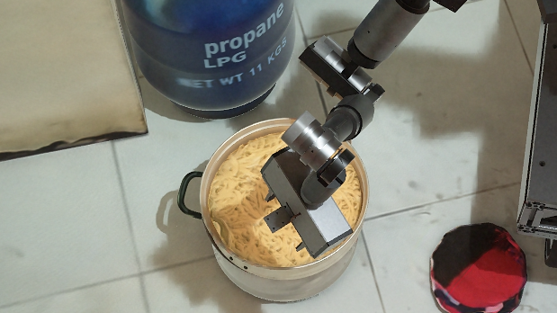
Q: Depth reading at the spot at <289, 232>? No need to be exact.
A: Looking through the camera, the spot at <289, 232> is about 7 feet away.
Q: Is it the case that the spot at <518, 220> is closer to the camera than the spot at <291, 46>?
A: yes
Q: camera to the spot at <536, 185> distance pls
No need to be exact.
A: The spot at <536, 185> lies at roughly 6 feet from the camera.
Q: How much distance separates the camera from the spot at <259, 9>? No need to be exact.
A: In this image, the depth of the spot at <259, 9> is roughly 7 feet.
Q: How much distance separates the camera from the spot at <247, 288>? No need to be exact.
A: The spot at <247, 288> sits 7 feet from the camera.
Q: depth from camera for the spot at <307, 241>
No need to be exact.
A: The camera depth at the spot at <307, 241> is 6 feet.
